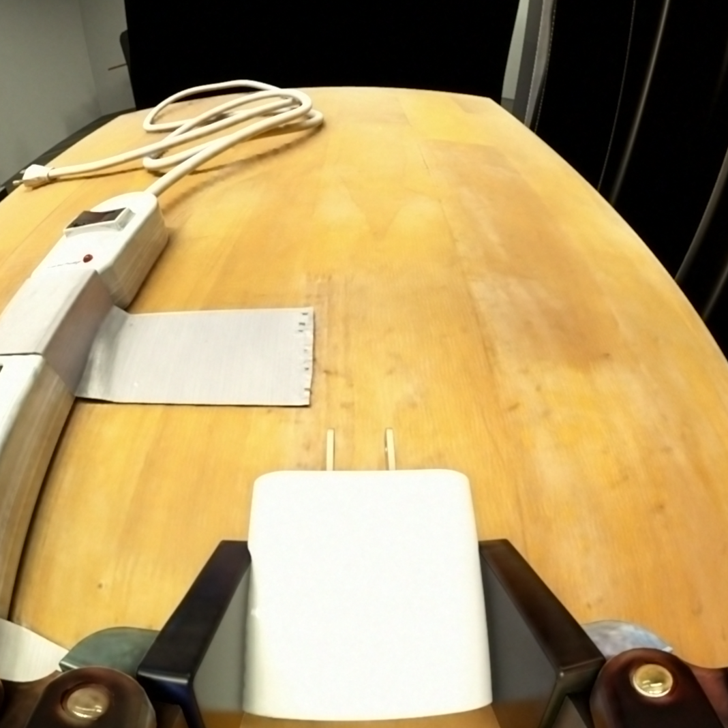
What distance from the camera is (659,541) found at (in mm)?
97

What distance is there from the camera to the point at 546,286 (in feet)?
0.583

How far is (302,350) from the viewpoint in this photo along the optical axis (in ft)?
0.468

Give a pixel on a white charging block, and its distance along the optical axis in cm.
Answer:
(355,560), 5.7 cm

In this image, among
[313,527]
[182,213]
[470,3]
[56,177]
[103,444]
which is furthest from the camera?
[470,3]

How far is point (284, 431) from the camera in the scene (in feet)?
0.401

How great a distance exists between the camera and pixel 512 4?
386 mm

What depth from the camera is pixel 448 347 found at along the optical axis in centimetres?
14.8

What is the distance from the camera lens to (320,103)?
16.20 inches

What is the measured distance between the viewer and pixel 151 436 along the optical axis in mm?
118

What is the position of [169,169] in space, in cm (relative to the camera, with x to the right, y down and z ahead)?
(-15.9, -16.3, 27.5)

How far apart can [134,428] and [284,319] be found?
70 mm

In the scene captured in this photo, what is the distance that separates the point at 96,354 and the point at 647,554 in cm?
21.1

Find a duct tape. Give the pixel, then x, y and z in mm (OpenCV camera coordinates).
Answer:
[224,367], at (-50, 1, 137)

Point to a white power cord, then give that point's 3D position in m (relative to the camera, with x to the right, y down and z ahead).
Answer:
[199, 155], at (-0.110, -0.143, 0.230)

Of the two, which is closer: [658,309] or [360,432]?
[360,432]

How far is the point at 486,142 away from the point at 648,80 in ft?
0.610

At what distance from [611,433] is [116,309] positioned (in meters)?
0.206

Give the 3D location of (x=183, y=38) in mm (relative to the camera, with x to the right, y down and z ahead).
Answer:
(-272, -510, 427)

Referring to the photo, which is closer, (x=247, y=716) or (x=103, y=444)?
(x=247, y=716)
